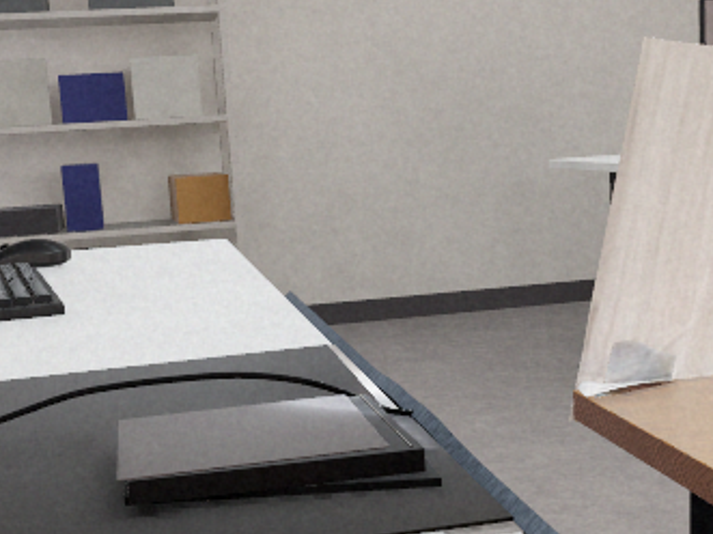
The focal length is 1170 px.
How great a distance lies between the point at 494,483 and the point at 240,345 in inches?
16.74

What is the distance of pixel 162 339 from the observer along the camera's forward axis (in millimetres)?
953

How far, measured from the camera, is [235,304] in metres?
1.118

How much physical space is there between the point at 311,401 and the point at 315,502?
4.81 inches

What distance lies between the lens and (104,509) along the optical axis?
0.510m

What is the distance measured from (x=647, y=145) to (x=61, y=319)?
594 mm

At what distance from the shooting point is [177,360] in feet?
2.812

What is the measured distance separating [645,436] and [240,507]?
24.8 cm

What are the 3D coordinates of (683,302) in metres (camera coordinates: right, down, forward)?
(0.209, 0.023, 0.747)

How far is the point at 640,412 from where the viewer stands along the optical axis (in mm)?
674

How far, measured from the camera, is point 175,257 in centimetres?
158.9

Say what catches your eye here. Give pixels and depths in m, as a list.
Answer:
- flat rectangular box (330, 448): 0.523 m

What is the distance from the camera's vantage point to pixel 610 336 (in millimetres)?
740

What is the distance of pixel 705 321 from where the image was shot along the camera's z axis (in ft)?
2.466

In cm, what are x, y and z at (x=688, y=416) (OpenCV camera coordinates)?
(18.8, 8.5, 65.8)
